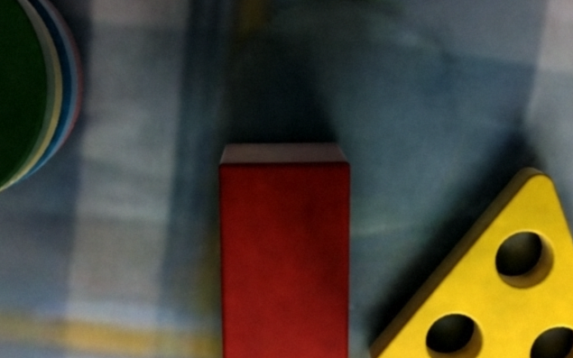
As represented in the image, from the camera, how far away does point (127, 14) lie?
0.17m

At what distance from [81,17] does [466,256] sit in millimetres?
92

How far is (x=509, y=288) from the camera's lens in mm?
171

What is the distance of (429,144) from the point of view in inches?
6.84

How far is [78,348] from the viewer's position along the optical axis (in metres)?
0.18

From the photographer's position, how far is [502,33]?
170 mm

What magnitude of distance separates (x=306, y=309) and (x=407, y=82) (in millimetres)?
52

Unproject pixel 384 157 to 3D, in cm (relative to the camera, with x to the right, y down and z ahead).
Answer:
(2.1, -0.4, 17.4)

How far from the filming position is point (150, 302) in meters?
0.18

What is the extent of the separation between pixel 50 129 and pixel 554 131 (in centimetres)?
10.1

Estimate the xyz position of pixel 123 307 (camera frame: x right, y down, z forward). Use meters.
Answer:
(-0.036, 0.028, 0.179)

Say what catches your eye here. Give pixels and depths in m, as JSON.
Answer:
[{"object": "red block", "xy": [272, 261], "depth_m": 0.151}]

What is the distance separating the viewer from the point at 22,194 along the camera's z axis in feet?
0.57

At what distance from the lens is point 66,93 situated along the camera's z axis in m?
0.15
